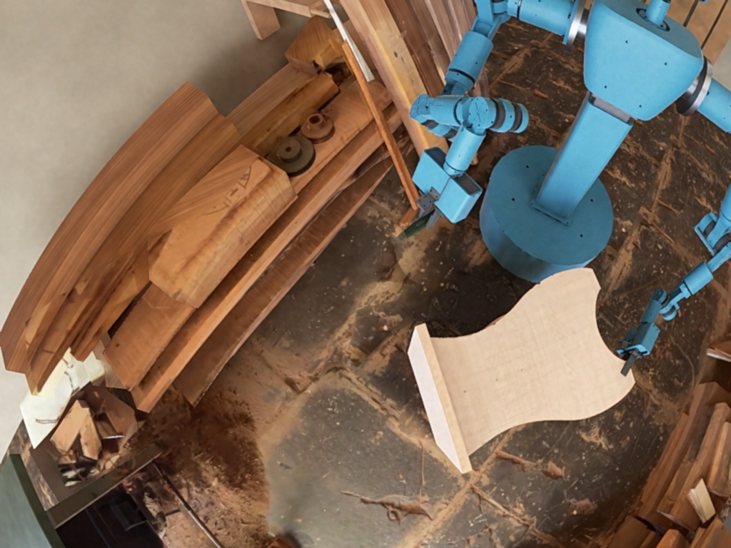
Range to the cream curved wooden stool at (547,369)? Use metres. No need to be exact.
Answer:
0.83 m.
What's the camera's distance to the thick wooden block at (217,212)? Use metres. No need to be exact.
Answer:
0.99 m.
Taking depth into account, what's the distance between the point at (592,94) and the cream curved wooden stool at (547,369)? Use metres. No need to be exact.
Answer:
0.74 m.
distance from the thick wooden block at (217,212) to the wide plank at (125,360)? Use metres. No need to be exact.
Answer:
0.67 m.
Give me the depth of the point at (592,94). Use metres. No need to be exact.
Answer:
0.68 m.
